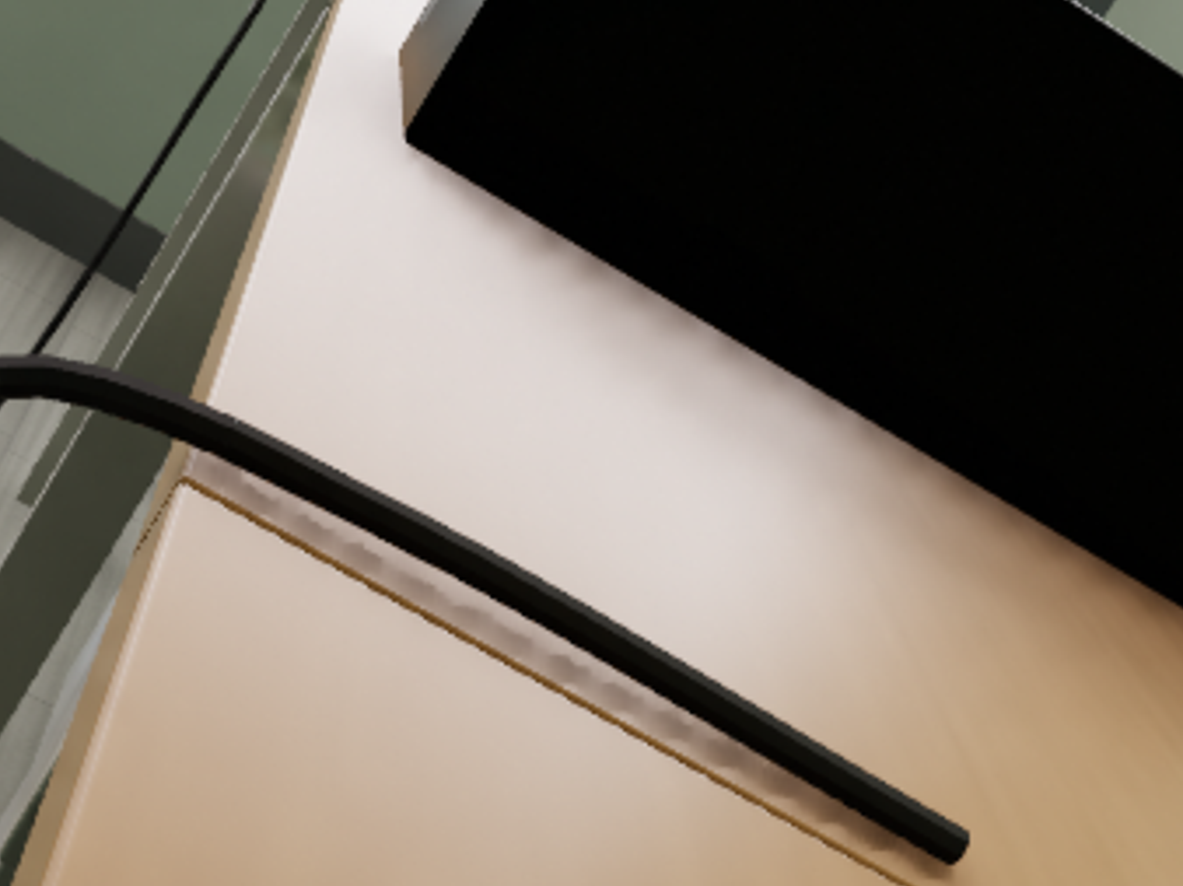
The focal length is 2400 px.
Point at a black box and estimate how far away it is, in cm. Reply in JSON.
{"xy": [761, 92], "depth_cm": 71.5}
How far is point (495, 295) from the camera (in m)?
0.60
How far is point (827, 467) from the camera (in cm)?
65.2
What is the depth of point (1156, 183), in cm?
73.3
